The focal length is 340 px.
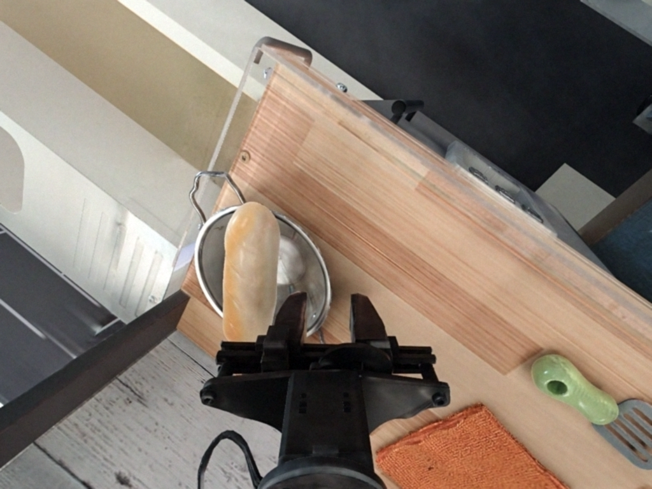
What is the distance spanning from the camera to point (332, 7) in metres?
0.63

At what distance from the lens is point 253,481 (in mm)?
110

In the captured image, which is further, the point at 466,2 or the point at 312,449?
the point at 466,2

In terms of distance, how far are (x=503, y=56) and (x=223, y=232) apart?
592 mm

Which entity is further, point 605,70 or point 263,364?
point 605,70

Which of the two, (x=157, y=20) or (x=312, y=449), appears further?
(x=157, y=20)

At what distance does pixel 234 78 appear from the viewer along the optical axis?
283mm

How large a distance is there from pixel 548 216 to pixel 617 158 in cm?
25.1

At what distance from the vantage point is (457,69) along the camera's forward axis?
0.60 meters

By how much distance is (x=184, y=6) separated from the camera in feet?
1.13

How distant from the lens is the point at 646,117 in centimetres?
47.1

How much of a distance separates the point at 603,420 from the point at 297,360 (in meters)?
0.17

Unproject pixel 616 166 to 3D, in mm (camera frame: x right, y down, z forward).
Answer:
(493, -133, 573)

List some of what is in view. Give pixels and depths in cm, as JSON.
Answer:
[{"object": "orange cloth", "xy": [489, 457], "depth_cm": 23.0}, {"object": "bun", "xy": [252, 275], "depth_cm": 18.2}]

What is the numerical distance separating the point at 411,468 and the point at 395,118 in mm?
300

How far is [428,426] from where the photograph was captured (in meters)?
0.24

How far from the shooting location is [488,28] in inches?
22.21

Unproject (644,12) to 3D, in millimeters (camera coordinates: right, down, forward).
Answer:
(343, -250, 364)
